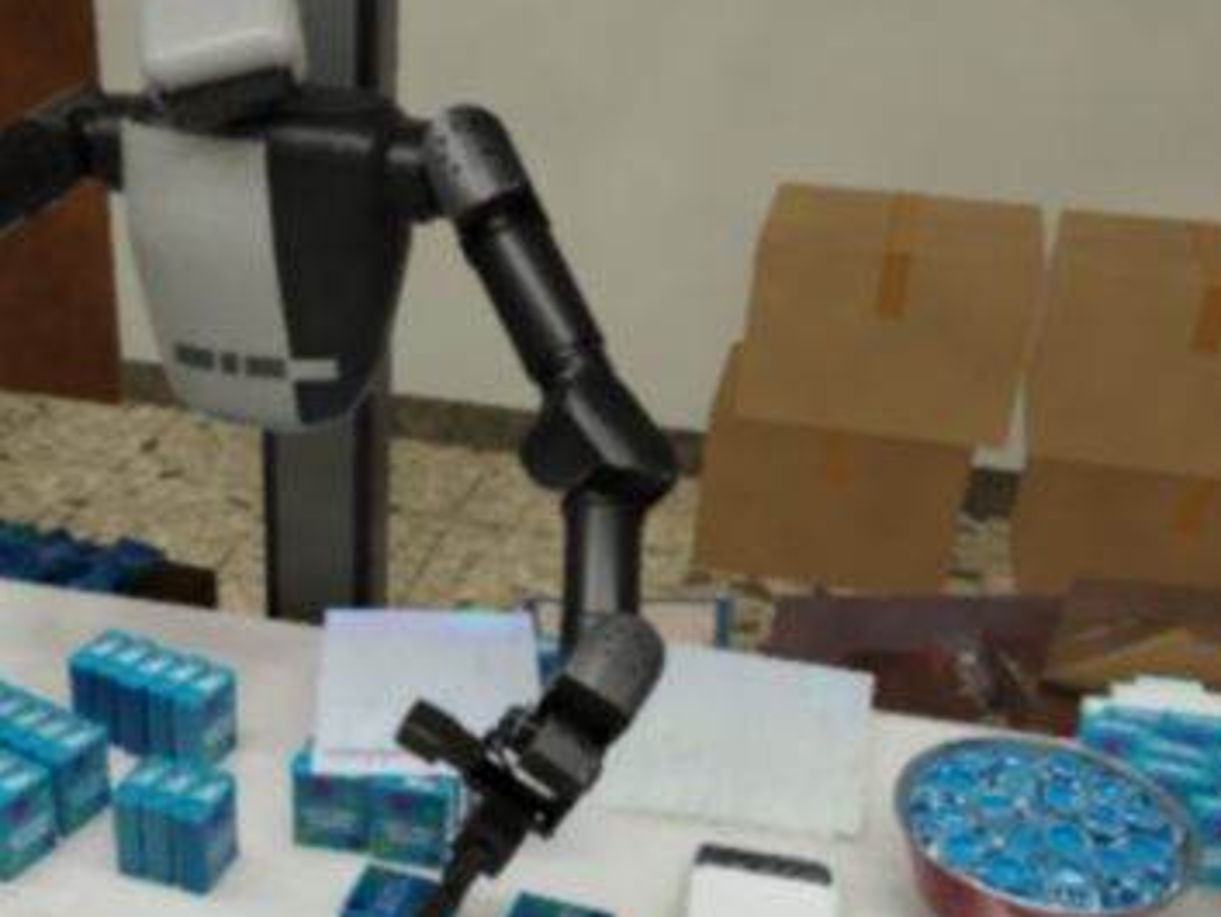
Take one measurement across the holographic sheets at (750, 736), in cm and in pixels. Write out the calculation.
True span: about 25.1 cm
Edge pixels: (650, 724), (867, 752)
Span in pixels = sqrt((867 - 650)^2 + (752 - 724)^2) = 219 px
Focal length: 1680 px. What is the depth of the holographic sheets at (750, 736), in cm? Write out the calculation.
Distance from the camera = focal length * true span / span in pixels = 1680 * 25.1 / 219 = 192.5 cm
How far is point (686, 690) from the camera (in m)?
2.06
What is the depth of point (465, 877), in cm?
155.3
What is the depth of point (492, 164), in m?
1.64
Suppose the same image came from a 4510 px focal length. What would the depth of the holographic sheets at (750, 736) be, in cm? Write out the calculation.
Distance from the camera = focal length * true span / span in pixels = 4510 * 25.1 / 219 = 516.9 cm
